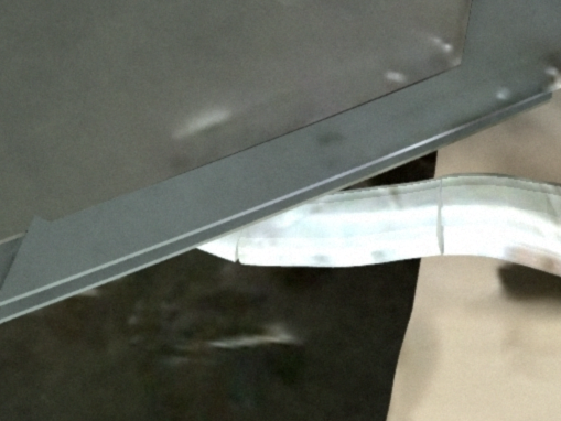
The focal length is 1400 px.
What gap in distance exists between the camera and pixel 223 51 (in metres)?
0.258

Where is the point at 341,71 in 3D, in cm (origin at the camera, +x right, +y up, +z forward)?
(1.1, 2.6, 26.0)

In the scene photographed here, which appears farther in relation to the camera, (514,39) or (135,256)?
(514,39)

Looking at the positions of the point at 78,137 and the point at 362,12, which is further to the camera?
the point at 362,12

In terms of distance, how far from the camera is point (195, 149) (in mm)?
243

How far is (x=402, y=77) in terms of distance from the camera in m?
0.261

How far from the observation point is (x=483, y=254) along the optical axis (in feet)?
0.792

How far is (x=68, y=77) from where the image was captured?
24.9 centimetres

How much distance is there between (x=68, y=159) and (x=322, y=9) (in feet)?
0.202

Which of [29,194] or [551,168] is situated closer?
[29,194]

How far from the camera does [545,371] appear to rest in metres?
0.255

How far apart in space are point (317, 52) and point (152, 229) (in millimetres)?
53

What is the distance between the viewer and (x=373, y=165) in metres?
0.253

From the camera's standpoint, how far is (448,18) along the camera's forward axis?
27.2 cm

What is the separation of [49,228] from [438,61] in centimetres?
8.3

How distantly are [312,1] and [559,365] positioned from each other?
83mm

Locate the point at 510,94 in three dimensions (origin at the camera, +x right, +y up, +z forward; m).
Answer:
(0.043, 0.022, 0.264)
